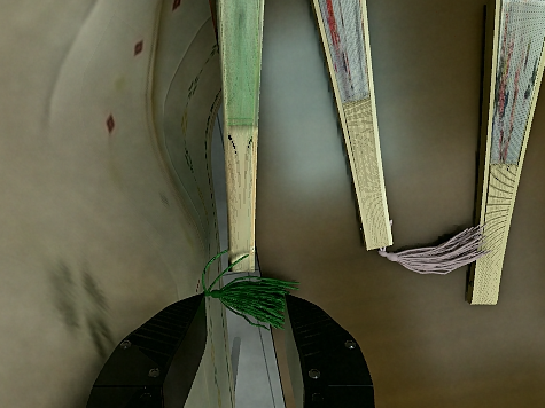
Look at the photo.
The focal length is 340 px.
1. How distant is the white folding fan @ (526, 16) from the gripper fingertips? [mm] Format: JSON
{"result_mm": 250}
